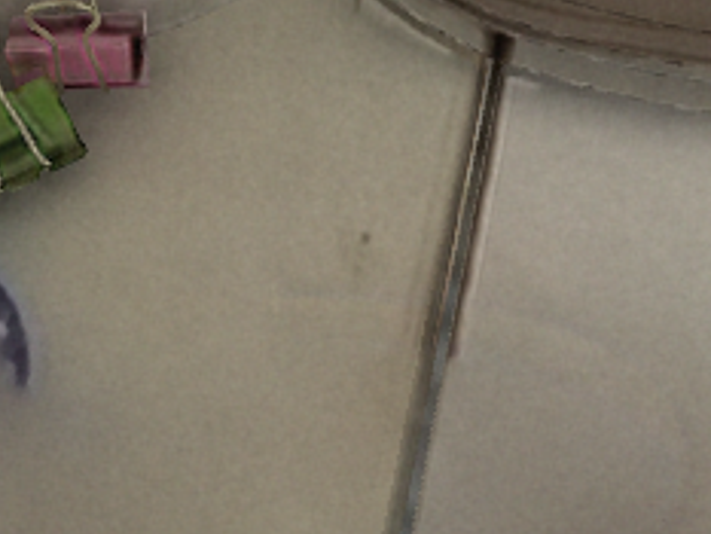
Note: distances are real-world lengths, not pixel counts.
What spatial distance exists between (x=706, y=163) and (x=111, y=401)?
9.1 centimetres

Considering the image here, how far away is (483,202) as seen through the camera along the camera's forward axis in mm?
283

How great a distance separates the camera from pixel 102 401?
0.865 feet

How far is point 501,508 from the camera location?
25.4 cm

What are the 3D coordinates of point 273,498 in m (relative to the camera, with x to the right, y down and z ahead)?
(-0.010, 0.029, 0.254)

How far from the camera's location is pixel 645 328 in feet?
0.88

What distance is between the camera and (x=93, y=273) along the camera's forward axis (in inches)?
10.87

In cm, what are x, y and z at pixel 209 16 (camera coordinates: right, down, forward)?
(-2.2, -3.8, 30.4)

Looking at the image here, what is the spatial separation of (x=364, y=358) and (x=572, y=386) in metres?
0.03

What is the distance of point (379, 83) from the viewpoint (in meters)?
0.29

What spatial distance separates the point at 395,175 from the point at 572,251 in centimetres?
2.7

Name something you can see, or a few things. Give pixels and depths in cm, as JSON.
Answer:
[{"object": "green binder clip", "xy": [1, 157], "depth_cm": 28.1}, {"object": "brown leather sheet", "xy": [587, 28], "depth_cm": 29.3}]

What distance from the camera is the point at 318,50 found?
0.982ft

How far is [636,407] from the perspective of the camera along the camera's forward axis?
262 millimetres
